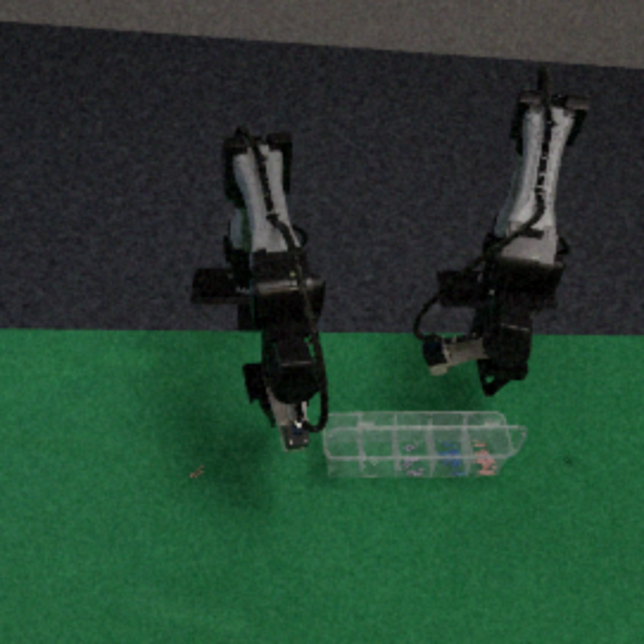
Question: What distance is the spot at pixel (243, 217) from the camera at, in centimetres?
Answer: Somewhere near 128.5 cm.

Question: Depth reading at the spot at pixel (215, 291), in centimetres?
Answer: The depth is 152.7 cm.

Question: Where along the depth axis is the clear compartment box seen at (388, 443), counting from the camera, in centimetres?
Answer: Estimated at 116.8 cm.

Question: What depth does the camera see the spot at pixel (531, 100) at, in centimetres?
Answer: Roughly 118.1 cm.

Question: Could you estimate how far the spot at pixel (557, 120) is from the camera, in centimetres?
Answer: 116.3 cm.

Question: What's the depth of the spot at pixel (481, 357) in this frame, in centimetres?
Answer: Roughly 123.1 cm from the viewpoint.

